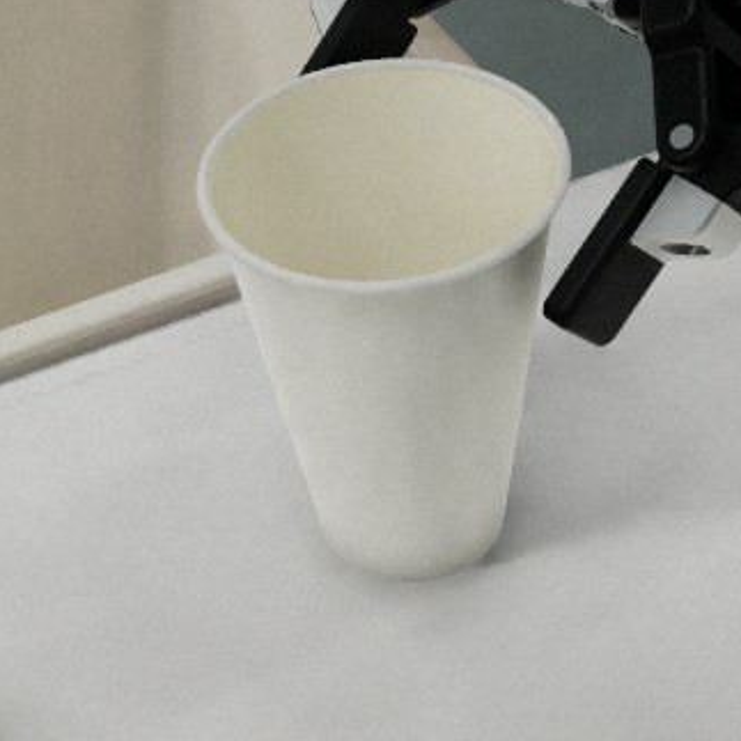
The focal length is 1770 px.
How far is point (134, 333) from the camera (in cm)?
52.3
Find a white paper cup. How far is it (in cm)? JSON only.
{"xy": [375, 235], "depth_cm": 42.7}
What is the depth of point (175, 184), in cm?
87.6
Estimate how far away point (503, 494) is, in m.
0.426
